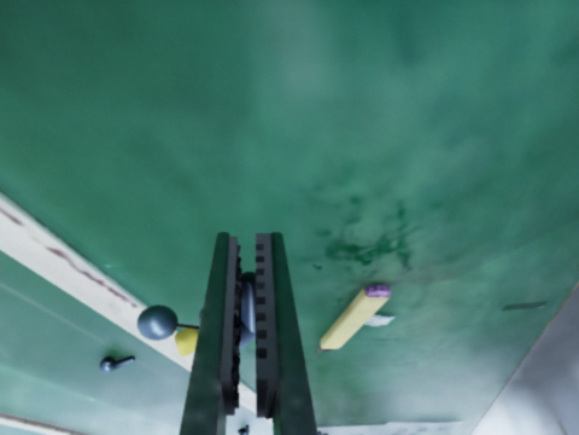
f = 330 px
Query: Tell me how far into the scene the blue grey earbud at (112, 365) sits, measured from the camera.
a. 22 cm
b. 32 cm
Result: b
Query: Out of the surface at (268, 278) and the dark blue grey ball at (159, 329), which one is the farther away?
a. the surface at (268, 278)
b. the dark blue grey ball at (159, 329)
Result: b
Query: what is distance of the surface at (526, 27) to the camera
a. 41 cm
b. 12 cm
c. 77 cm
d. 22 cm
Result: b
Query: Which is the more faraway one, the surface at (235, 148) or the surface at (449, 318)?
a. the surface at (449, 318)
b. the surface at (235, 148)
Result: a
Query: Need to know the nearer one: the surface at (492, 352) or the surface at (217, 305).
a. the surface at (217, 305)
b. the surface at (492, 352)
Result: a
